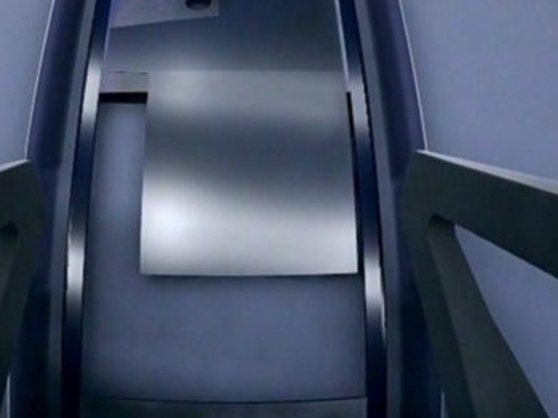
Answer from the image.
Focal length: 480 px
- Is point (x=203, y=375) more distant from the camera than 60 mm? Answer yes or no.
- Yes
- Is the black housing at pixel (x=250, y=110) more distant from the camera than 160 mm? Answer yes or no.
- No
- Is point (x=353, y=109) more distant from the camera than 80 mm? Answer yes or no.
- Yes
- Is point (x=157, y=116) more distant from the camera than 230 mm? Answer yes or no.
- No
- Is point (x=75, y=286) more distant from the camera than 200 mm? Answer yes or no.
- No
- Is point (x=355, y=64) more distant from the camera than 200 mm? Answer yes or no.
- No
